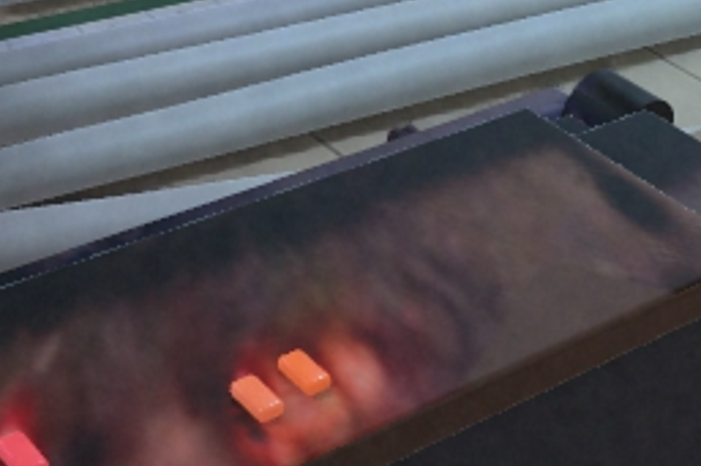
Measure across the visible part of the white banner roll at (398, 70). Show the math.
Actual span ≈ 5.5 cm
Opposite edges: (393, 49), (407, 106)
Span in the image = √((407 - 393)² + (106 - 49)²) = 59 px
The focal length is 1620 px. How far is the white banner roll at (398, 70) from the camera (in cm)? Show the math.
Depth = focal length · actual span / span in the image = 1620 · 5.5 / 59 = 151.0 cm
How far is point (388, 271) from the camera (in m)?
0.835
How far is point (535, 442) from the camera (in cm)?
83.4
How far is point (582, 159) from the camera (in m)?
0.941
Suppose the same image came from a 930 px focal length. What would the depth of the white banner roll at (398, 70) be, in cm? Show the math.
Depth = focal length · actual span / span in the image = 930 · 5.5 / 59 = 86.7 cm
